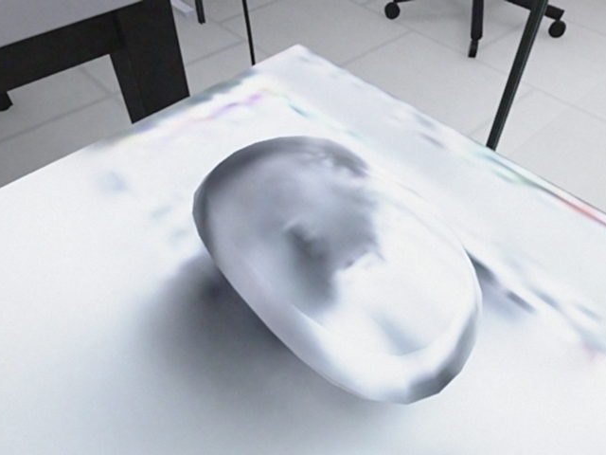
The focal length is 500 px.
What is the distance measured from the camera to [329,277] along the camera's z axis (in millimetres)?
151

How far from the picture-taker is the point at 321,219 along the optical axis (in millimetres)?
164

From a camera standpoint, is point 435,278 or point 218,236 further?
point 218,236

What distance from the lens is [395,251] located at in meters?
0.156

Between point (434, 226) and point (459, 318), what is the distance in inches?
1.32

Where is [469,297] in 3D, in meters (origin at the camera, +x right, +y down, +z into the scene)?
(0.052, 0.022, 0.156)

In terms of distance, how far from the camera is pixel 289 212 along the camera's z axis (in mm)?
167

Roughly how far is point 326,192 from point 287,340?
51mm

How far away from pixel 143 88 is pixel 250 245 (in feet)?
1.174

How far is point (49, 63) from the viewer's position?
0.415 m

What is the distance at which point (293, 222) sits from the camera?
16.4cm

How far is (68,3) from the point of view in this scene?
344mm

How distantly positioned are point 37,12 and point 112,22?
4.00 inches

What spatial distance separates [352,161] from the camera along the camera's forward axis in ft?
0.614

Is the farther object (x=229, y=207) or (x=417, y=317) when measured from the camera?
(x=229, y=207)

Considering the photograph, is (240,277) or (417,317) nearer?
(417,317)

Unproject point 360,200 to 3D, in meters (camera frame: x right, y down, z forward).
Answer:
(0.019, -0.009, 0.170)

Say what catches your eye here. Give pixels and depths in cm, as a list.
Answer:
- computer mouse [372,300]: 14.7 cm
